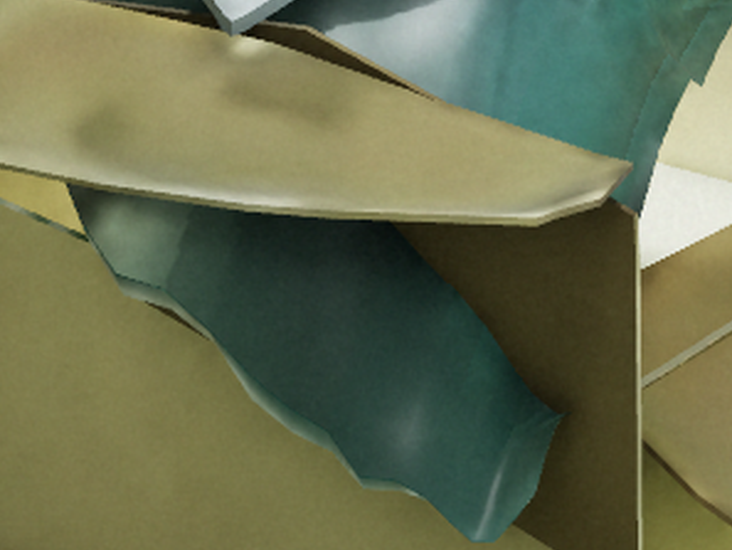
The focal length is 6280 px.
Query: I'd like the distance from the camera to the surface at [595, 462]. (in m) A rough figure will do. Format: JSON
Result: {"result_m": 2.4}
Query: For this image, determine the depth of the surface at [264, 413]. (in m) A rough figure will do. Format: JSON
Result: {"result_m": 2.5}
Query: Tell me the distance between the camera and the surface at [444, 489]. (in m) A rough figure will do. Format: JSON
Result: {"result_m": 2.4}
